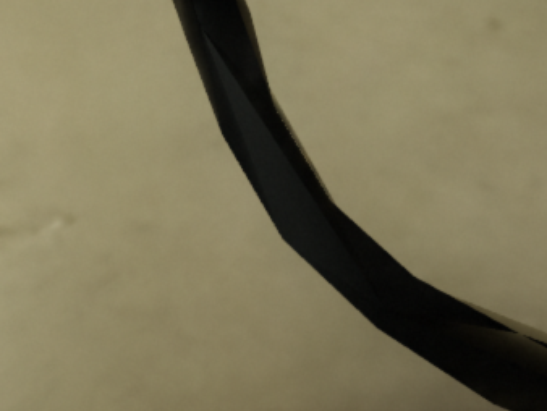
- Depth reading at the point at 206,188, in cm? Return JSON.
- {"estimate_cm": 13.6}
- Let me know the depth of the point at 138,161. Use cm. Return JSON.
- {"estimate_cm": 13.6}
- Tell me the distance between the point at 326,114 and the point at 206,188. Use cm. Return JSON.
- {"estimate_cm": 1.5}
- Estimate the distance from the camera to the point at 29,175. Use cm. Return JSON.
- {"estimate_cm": 13.6}
